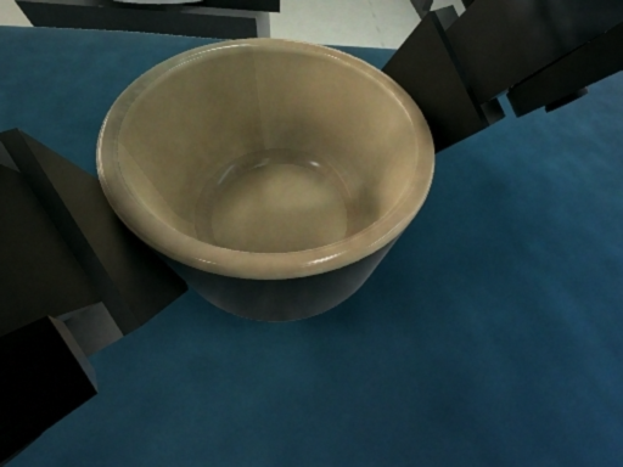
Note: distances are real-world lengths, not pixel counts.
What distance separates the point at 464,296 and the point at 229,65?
0.092m

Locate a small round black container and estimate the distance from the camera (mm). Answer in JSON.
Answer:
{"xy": [267, 141], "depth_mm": 78}

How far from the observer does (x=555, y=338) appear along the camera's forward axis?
0.077m

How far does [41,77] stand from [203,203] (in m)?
0.122

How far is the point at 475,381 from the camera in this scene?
70 mm

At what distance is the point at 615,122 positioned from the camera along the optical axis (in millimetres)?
134

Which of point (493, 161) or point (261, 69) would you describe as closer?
point (261, 69)

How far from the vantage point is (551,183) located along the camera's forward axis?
0.109 m

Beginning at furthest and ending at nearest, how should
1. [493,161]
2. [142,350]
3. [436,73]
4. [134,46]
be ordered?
1. [134,46]
2. [493,161]
3. [142,350]
4. [436,73]

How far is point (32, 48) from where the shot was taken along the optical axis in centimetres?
12.6

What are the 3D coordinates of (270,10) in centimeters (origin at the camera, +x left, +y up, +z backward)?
(2.7, 14.6, -16.6)

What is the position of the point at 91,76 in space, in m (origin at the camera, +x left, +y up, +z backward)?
(0.103, 0.074, -0.119)

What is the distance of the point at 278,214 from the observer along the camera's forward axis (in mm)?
71

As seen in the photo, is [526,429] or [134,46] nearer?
[526,429]

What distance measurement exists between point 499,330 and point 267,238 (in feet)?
0.246

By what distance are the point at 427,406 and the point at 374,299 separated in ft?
0.097

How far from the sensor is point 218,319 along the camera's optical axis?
0.237ft

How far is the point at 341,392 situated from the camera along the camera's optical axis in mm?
66
